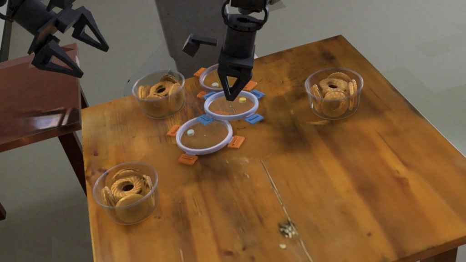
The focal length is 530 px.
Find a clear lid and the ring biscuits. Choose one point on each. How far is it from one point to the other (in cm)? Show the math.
Clear lid: pixel (230, 109), depth ~ 114.5 cm
Ring biscuits: pixel (343, 88), depth ~ 109.0 cm
Gap across the image ~ 23.7 cm
Depth gap = 114.5 - 109.0 = 5.5 cm
Total distance = sqrt(gap across the image**2 + depth gap**2) = sqrt(23.7**2 + 5.5**2) = 24.3 cm
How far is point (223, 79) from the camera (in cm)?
102.3
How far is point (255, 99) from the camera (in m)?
1.158
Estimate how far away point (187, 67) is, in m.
1.476
